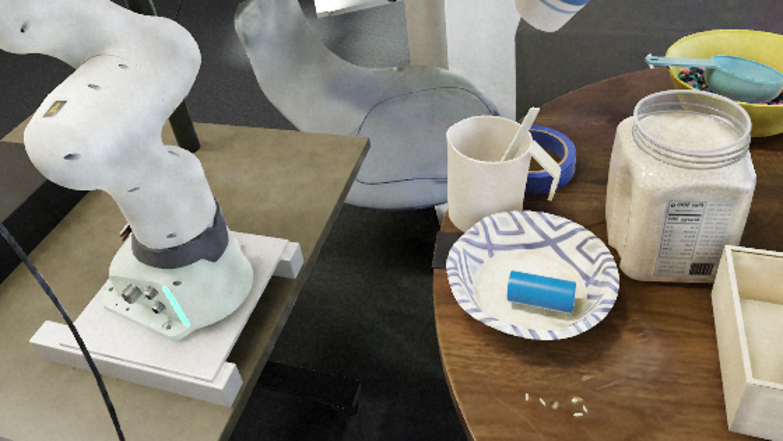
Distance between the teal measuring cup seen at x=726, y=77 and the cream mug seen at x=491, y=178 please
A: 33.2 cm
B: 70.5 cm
A
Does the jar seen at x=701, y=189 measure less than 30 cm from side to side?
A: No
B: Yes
B
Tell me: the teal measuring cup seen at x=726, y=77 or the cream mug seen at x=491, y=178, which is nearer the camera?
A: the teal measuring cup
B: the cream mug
B
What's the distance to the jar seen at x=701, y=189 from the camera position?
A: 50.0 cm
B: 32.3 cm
A
